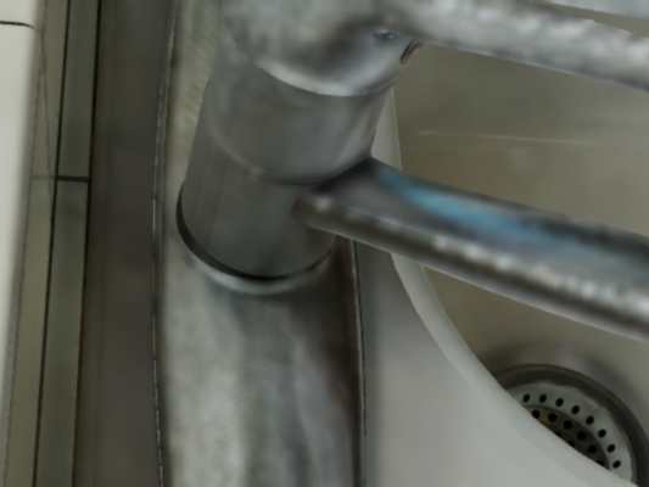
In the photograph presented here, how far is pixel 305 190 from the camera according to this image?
35.6cm

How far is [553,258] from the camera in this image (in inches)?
11.69

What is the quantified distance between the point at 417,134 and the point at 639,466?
210mm

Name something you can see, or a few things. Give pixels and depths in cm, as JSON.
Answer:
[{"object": "faucet", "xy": [218, 368], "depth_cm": 37.3}]

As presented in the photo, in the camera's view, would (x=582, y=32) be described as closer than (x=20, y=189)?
Yes

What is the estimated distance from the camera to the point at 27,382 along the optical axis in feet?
1.064

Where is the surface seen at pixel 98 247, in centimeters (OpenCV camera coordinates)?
(-6.8, 0.1, 40.2)

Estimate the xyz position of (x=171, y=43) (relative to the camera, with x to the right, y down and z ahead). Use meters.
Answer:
(-0.051, -0.067, 0.446)

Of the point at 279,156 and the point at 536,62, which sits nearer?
the point at 536,62

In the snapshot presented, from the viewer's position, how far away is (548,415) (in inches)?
25.74

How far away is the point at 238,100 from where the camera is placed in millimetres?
337

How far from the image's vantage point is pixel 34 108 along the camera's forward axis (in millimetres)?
324

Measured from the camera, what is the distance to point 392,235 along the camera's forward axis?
33.3 cm

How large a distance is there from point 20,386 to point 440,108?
448 millimetres

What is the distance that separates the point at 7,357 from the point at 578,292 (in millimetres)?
123

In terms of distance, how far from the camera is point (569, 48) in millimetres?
267

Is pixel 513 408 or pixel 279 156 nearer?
pixel 279 156

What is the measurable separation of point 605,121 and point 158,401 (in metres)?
0.427
